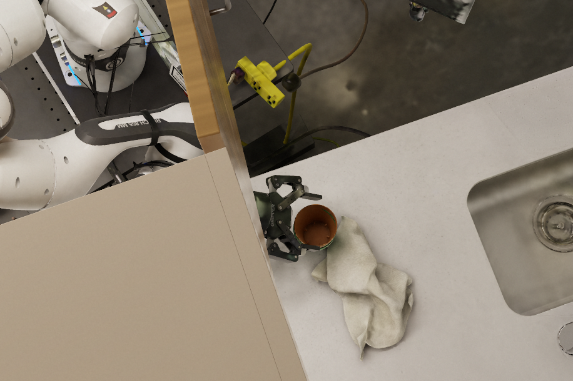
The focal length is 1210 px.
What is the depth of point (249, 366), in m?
0.918
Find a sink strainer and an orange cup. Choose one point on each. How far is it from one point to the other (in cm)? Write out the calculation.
Sink strainer: at (565, 228), depth ≈ 239.3 cm
Orange cup: at (311, 227), depth ≈ 220.4 cm
Gap in the image plane ≈ 50.3 cm
Depth gap = 239.3 − 220.4 = 18.9 cm
Straight-line distance = √(gap in the image plane² + depth gap²) = √(50.3² + 18.9²) = 53.7 cm
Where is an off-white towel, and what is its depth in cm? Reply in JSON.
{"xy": [366, 293], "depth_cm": 214.7}
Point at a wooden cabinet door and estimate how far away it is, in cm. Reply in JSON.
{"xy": [190, 5], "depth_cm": 100.6}
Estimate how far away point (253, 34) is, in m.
2.374
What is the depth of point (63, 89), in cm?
230.3
